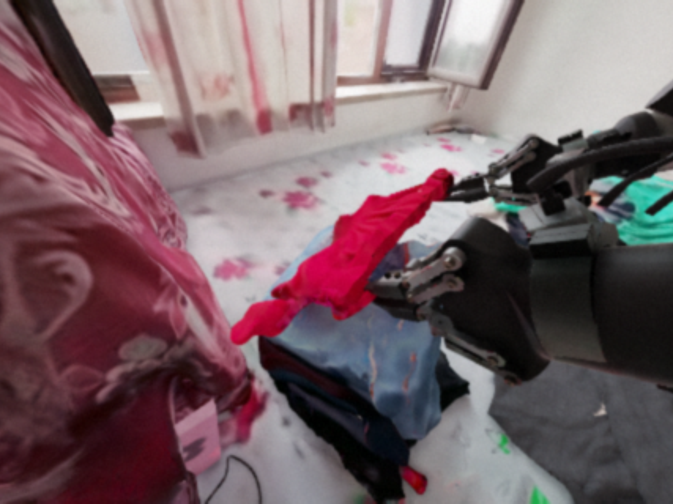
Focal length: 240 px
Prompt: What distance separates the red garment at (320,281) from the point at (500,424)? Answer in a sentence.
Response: Between the red garment at (320,281) and the point at (500,424), the distance is 569mm.

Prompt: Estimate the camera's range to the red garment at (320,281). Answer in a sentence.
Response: Relative to the camera, the red garment at (320,281) sits at a depth of 222mm.

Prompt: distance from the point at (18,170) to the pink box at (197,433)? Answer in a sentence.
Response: The pink box at (197,433) lies at a distance from the point at (18,170) of about 391mm.

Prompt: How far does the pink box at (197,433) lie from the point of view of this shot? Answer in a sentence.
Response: Along the camera's viewing axis, the pink box at (197,433) is 360mm out.

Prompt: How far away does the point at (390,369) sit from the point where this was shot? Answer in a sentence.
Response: Seen from the camera, the point at (390,369) lies at a depth of 283mm.

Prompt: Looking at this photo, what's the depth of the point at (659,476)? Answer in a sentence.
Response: The camera sees the point at (659,476) at a depth of 474mm.

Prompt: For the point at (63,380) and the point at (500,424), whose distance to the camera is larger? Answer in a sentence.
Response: Comparing how far the point at (63,380) and the point at (500,424) are from the camera, the farther is the point at (500,424).

